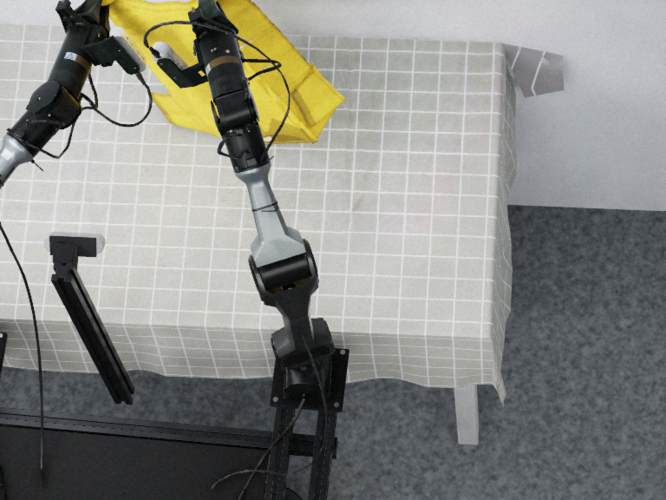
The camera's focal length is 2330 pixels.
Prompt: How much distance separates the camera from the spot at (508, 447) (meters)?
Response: approximately 4.7 m

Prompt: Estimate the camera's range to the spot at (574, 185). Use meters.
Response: approximately 4.7 m

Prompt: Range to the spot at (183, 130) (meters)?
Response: approximately 4.1 m

